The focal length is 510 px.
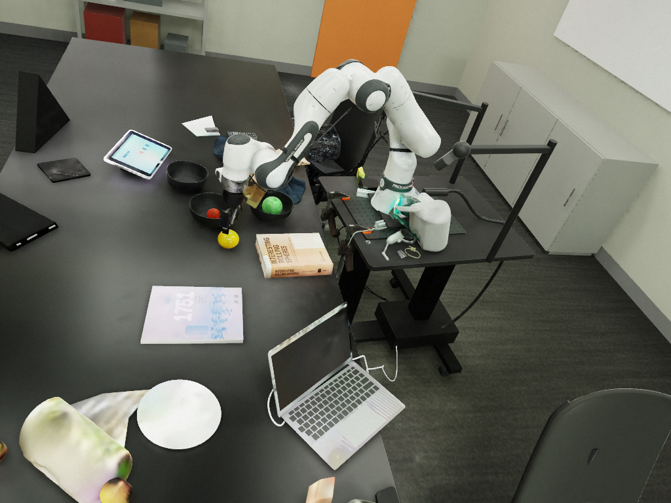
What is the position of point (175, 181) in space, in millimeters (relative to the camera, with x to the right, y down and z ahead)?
(-621, -273, 1963)

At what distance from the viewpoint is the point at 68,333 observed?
4.618 ft

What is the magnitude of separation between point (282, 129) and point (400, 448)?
1646 mm

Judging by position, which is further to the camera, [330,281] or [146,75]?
[146,75]

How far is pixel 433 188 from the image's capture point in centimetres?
206.9

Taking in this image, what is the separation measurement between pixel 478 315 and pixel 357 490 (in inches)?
74.90

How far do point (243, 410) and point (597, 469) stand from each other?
1056 mm

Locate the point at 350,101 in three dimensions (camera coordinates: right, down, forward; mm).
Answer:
(86, -836, 2827)

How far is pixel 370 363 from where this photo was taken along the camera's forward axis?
2511mm

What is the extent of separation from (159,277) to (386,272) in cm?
168.5

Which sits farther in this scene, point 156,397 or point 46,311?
point 46,311

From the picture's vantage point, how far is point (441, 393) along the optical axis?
246.5cm

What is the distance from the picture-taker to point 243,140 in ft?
5.112

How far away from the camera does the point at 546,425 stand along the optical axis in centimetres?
134.9

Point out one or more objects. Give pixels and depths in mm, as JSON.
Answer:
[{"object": "laptop", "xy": [350, 402], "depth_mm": 1418}, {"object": "white plate", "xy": [187, 425], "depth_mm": 1274}, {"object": "black bowl", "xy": [183, 173], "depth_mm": 2097}, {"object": "book", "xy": [300, 251], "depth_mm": 1832}]

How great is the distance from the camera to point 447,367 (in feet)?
8.194

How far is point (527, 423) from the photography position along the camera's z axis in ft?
7.998

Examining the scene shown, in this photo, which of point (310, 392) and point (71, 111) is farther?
point (71, 111)
